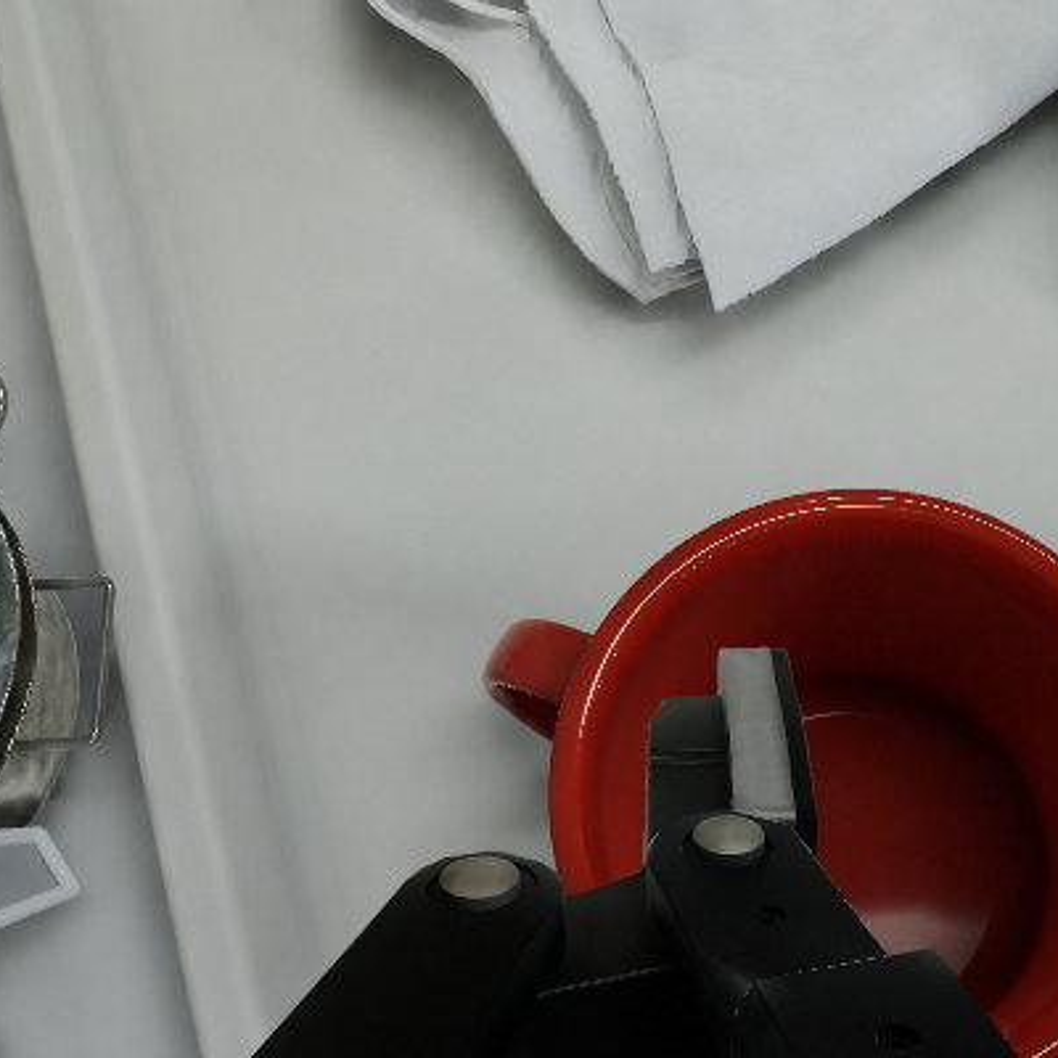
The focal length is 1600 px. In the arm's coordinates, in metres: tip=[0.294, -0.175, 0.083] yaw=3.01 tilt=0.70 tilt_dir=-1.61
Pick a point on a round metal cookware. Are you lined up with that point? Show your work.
Round metal cookware: pixel (6, 638)
Where the gripper would land, going straight down: (907, 904)
Offset right in the picture ≈ -0.163 m
Offset up in the picture ≈ 0.046 m
Picture right, in the arm's axes = (cos(yaw), sin(yaw)) = (cos(3.01), sin(3.01)) = (-0.991, 0.131)
Picture up, in the arm's axes = (-sin(yaw), cos(yaw)) = (-0.131, -0.991)
Move = offset right × picture right + offset up × picture up = -0.163 × (-0.991, 0.131) + 0.046 × (-0.131, -0.991) = (0.156, -0.067) m
Target = tip + move = (0.294, -0.175) + (0.156, -0.067) = (0.450, -0.242) m
Length of the move = √(0.156² + (-0.067)²) = 0.170 m
Lined up (within 0.02 m)? 0.170 ≥ 0.02, so no
